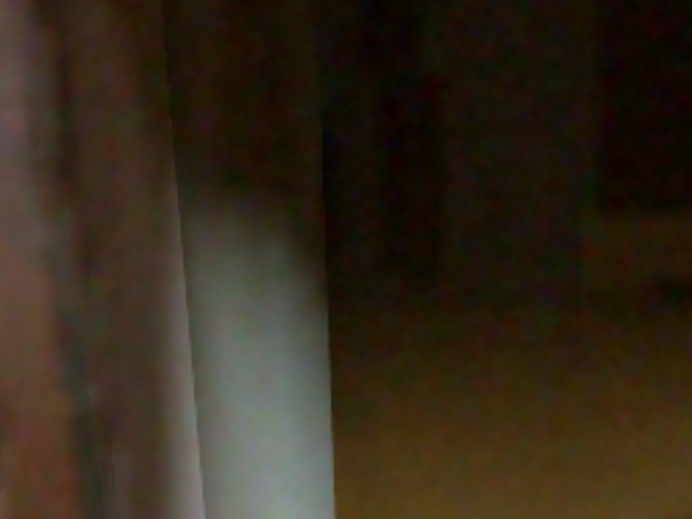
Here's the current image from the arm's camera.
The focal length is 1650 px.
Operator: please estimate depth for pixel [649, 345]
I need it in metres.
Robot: Approx. 0.152 m
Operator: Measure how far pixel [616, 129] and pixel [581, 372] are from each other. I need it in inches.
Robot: Approx. 1.0 in
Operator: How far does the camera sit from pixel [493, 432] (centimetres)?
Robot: Approx. 15.7 cm
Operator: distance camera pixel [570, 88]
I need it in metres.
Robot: Approx. 0.137 m
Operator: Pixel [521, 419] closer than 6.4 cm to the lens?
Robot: No
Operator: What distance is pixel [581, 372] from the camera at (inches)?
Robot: Approx. 6.0 in
